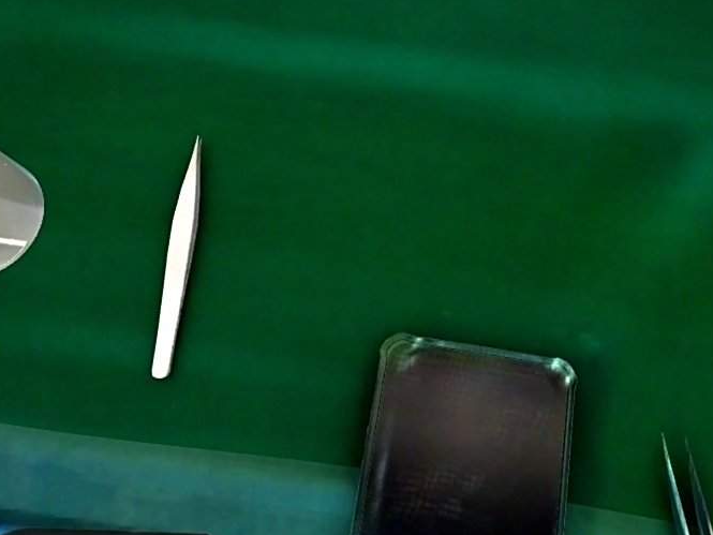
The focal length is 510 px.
> How far off is the tweezers @ [702, 528] from the spot at pixel [104, 167]? Use a full sentence.
A string stretched from the spot at pixel [104, 167] to the tweezers @ [702, 528] would measure 30.6 cm.
> I want to know how far the tweezers @ [702, 528] is from the camera. Use a full sentence.
The range from the camera to the tweezers @ [702, 528] is 19.2 cm.
> the spot at pixel [306, 171] further than 39 cm from cam
No.
> i need the depth for the spot at pixel [24, 114]
Use a full sentence.
The z-distance from the camera to the spot at pixel [24, 114] is 27.6 cm.
> Out of the spot at pixel [662, 437] and the spot at pixel [29, 355], which one is the farther away? Use a full sentence.
Comparing the spot at pixel [29, 355] and the spot at pixel [662, 437], the more distant object is the spot at pixel [29, 355].
> Which object, the spot at pixel [212, 28] or the spot at pixel [597, 443], has more distance to the camera? Use a full sentence.
Given the spot at pixel [212, 28] and the spot at pixel [597, 443], the farther one from the lens is the spot at pixel [212, 28].
> Find the depth of the spot at pixel [104, 167]. Use a full sentence.
The picture puts the spot at pixel [104, 167] at a depth of 26.4 cm.
